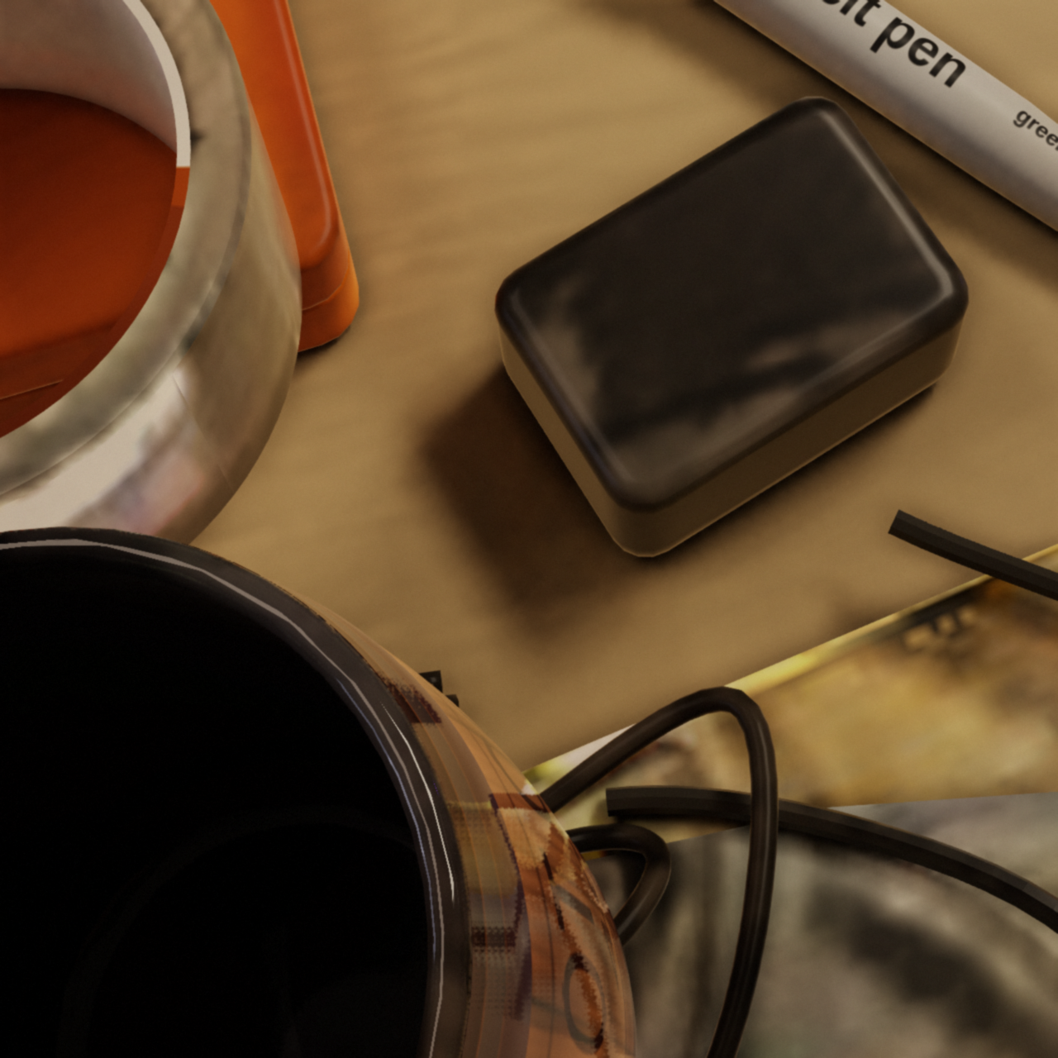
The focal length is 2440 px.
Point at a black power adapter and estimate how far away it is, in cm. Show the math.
Location: (661, 412)
Endpoints: (548, 437), (914, 207)
Size in pixels = √((914 - 548)² + (437 - 207)²) = 432 px
Real size ≈ 6.2 cm
Depth = focal length × real size / size in pixels = 2440 × 6.2 / 432 = 35.0 cm
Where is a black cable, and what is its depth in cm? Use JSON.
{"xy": [754, 731], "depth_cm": 33.1}
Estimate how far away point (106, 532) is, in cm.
23.7
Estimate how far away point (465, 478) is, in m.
0.37
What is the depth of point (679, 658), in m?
0.36
